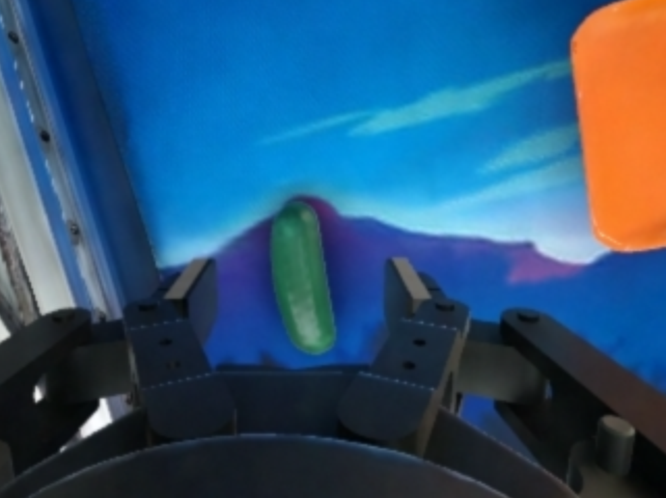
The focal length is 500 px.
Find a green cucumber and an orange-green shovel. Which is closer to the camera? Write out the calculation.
Green cucumber: pixel (293, 225), depth ≈ 22.7 cm
Orange-green shovel: pixel (660, 113), depth ≈ 19.2 cm
Depths: 19.2 < 22.7
Answer: orange-green shovel
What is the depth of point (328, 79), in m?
0.234
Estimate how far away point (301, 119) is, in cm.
23.9
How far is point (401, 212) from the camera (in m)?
0.241
